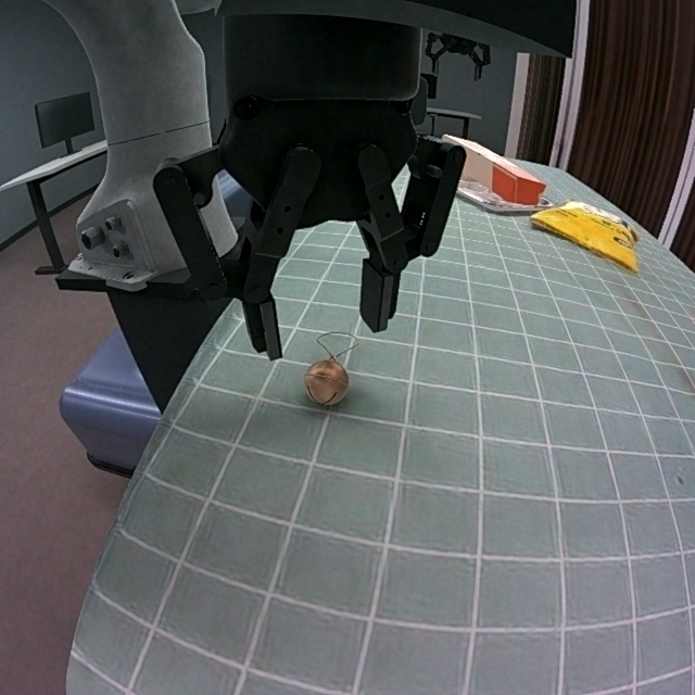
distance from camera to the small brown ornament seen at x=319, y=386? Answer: The small brown ornament seen at x=319, y=386 sits 20.4 centimeters from the camera.
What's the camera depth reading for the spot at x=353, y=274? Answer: From the lens, the spot at x=353, y=274 is about 34.6 centimeters away.
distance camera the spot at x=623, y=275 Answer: From where the picture was taken, the spot at x=623, y=275 is about 38.8 centimeters away.
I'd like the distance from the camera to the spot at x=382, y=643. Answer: Measured from the camera, the spot at x=382, y=643 is 11.7 centimeters away.
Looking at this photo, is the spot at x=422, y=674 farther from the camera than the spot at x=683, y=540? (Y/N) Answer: N
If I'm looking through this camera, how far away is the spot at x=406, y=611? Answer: In camera coordinates, the spot at x=406, y=611 has a depth of 12.8 centimeters.
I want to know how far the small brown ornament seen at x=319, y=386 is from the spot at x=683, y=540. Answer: The estimated distance from the spot at x=683, y=540 to the small brown ornament seen at x=319, y=386 is 25.4 centimeters.
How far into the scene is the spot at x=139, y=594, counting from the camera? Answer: The distance from the camera to the spot at x=139, y=594 is 12.3 centimeters.
